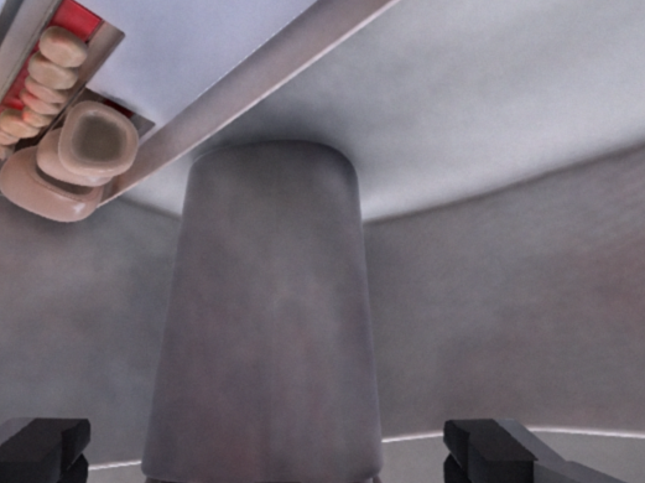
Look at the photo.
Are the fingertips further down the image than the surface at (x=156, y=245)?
yes
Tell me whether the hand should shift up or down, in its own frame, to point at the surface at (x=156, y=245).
up
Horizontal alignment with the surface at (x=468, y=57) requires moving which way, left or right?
right
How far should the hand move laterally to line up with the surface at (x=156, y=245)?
2.2 inches to the left
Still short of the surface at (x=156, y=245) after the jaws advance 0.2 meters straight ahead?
no
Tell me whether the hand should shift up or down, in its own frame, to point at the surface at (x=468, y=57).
up
